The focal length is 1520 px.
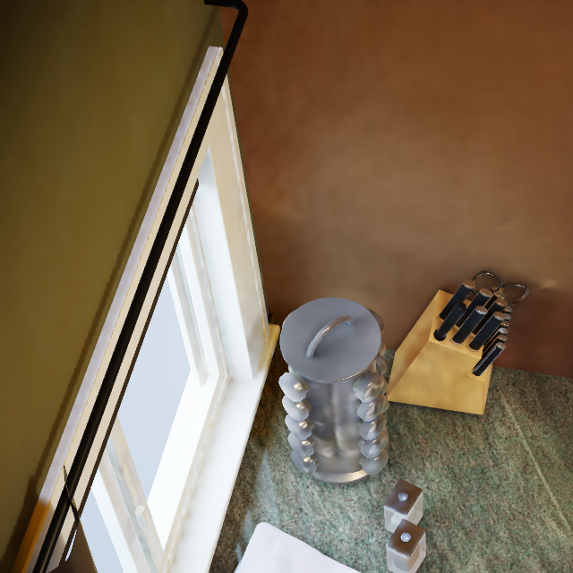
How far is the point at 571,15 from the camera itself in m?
2.046

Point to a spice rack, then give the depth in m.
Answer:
[330, 399], 2.467 m

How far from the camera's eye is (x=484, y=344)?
8.622 feet

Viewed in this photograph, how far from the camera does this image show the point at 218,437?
8.682 ft

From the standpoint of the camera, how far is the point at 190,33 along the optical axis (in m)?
2.080

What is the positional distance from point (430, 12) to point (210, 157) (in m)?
0.380

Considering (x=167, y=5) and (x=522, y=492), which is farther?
(x=522, y=492)

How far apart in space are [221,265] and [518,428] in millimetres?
647

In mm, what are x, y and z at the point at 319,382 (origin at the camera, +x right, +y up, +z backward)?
(52, -153, -2422)

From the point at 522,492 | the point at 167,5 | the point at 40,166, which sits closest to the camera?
the point at 40,166

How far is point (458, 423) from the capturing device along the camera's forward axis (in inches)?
107.01

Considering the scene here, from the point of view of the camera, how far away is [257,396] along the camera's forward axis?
269.0cm

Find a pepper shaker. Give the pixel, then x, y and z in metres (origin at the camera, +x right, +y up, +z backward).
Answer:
(406, 535), at (0.195, -0.408, -2.489)

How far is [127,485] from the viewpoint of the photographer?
2220 mm

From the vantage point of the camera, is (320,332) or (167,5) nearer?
(167,5)

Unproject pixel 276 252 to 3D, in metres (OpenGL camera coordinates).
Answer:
(-0.018, 0.060, -2.657)

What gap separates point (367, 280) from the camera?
8.728 feet

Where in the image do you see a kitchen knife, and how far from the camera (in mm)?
[499,317], 2477 mm

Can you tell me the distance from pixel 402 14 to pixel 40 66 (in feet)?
2.284

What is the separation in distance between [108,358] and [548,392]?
43.25 inches
